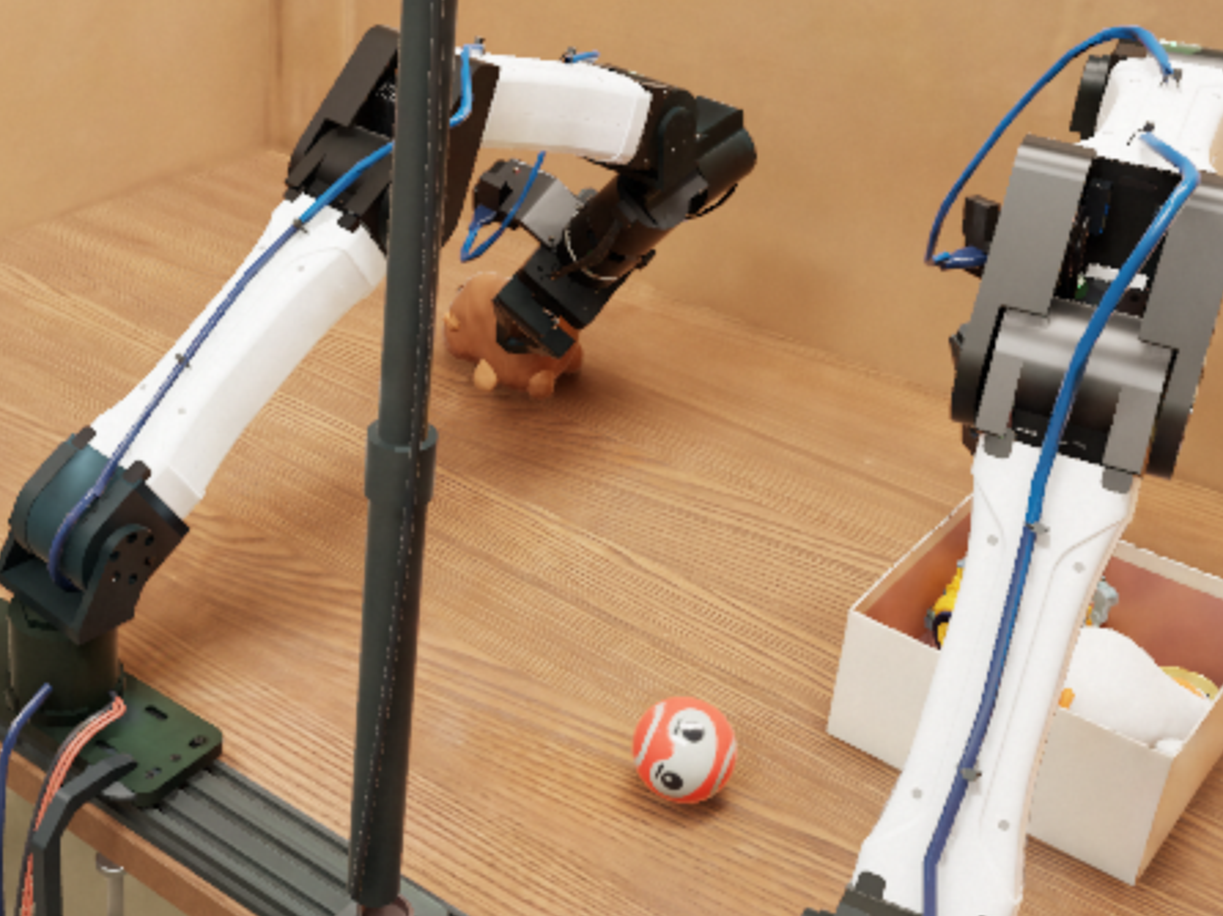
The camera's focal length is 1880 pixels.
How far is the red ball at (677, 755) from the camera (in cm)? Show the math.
True size ~ 5.9 cm
Endpoints: (647, 786), (720, 713)
Apparent size = sqrt((720 - 647)**2 + (786 - 713)**2) = 103 px
Distance from the camera = focal length * true size / apparent size = 1880 * 5.9 / 103 = 107.7 cm
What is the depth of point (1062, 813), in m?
1.05
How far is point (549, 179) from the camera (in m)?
1.42
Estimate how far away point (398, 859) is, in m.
0.93
